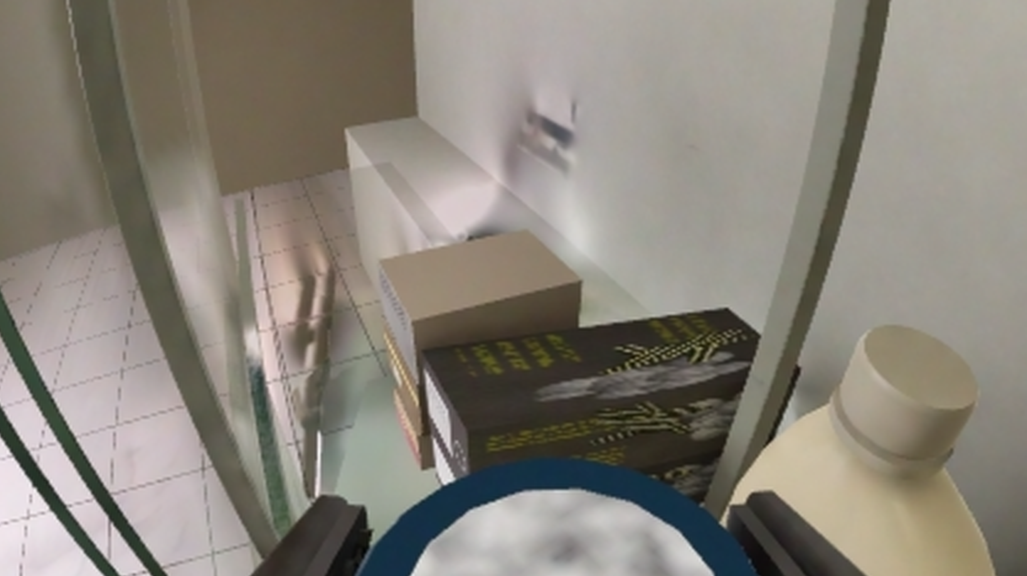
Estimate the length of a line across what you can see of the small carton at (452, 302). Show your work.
Physical size ≈ 12.0 cm
Edges: (389, 326), (563, 261)
Size in the image = √((563 - 389)² + (326 - 261)²) = 186 px
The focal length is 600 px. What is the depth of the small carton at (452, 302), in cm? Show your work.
Distance = focal length · physical size / size in the image = 600 · 12.0 / 186 = 38.7 cm
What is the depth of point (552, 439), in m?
0.30
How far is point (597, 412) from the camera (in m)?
0.30
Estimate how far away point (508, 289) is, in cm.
35.6
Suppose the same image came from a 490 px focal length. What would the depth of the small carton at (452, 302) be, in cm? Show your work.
Distance = focal length · physical size / size in the image = 490 · 12.0 / 186 = 31.6 cm
